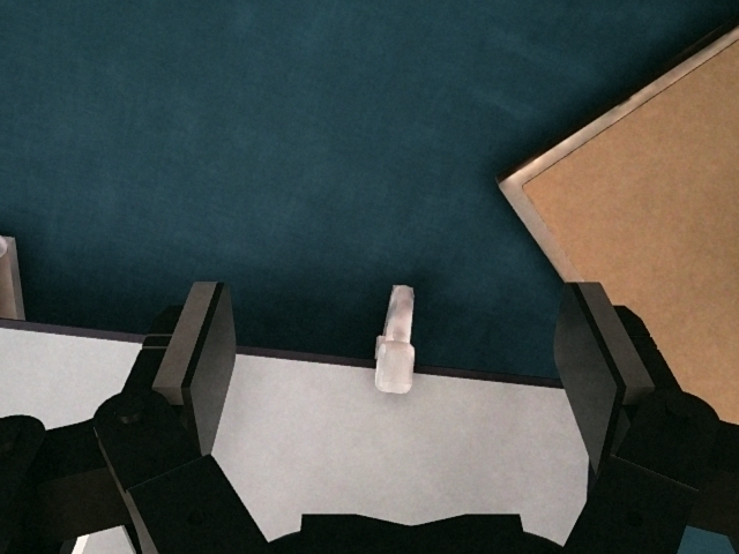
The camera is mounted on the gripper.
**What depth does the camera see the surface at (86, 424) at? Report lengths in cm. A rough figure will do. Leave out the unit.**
12

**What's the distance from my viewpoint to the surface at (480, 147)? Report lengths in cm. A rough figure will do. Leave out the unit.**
23

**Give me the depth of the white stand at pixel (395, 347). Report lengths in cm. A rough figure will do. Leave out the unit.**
22

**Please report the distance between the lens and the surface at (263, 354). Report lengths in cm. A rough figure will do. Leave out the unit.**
23

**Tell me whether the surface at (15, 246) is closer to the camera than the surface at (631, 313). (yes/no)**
no

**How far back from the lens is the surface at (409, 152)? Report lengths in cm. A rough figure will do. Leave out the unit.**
24

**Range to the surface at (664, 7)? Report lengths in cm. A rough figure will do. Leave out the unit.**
21

